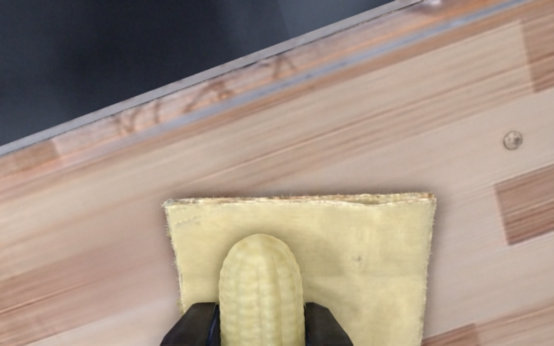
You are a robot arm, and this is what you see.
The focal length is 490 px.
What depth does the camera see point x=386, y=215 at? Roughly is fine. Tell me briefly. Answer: The z-distance from the camera to point x=386, y=215 is 0.19 m.
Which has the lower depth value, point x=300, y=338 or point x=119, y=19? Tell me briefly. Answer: Of point x=300, y=338 and point x=119, y=19, the lower depth value goes to point x=300, y=338.
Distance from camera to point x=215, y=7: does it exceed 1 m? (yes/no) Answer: no
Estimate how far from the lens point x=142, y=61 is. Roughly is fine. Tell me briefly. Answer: From the lens, point x=142, y=61 is about 0.70 m away.
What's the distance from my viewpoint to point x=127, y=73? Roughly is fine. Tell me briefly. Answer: The distance between the lens and point x=127, y=73 is 0.71 m.
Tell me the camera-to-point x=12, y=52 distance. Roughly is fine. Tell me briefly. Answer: The depth of point x=12, y=52 is 0.69 m.
